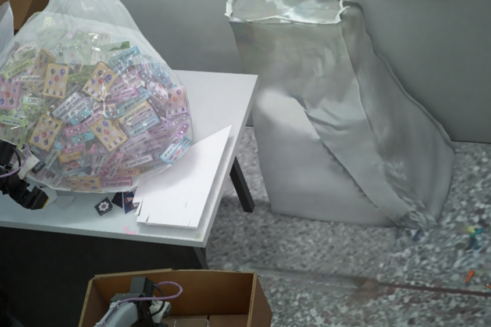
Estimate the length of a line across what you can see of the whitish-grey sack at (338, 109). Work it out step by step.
Physical size ≈ 50.4 cm
Opposite edges: (253, 129), (408, 94)
Apparent size = sqrt((408 - 253)^2 + (129 - 94)^2) = 159 px
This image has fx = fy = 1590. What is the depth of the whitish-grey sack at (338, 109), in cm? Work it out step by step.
Distance = focal length * physical size / apparent size = 1590 * 50.4 / 159 = 504.0 cm
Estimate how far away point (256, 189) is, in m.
5.295
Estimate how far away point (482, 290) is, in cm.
483.5
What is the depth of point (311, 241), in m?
5.107
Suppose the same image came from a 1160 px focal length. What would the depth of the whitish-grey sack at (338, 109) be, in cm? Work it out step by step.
Distance = focal length * physical size / apparent size = 1160 * 50.4 / 159 = 367.7 cm
